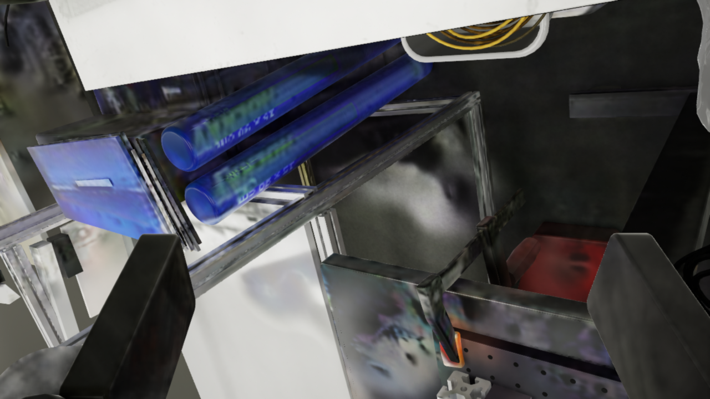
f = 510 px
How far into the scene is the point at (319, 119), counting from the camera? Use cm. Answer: 117.0 centimetres.
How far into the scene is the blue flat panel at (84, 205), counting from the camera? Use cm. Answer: 111.9 centimetres.
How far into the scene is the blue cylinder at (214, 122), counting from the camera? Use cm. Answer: 94.6 centimetres.
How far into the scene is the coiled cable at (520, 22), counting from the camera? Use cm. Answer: 74.8 centimetres.
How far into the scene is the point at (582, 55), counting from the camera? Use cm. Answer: 131.3 centimetres.
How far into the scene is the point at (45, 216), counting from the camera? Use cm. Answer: 130.8 centimetres.
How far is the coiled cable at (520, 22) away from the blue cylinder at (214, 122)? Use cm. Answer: 54.8 centimetres.
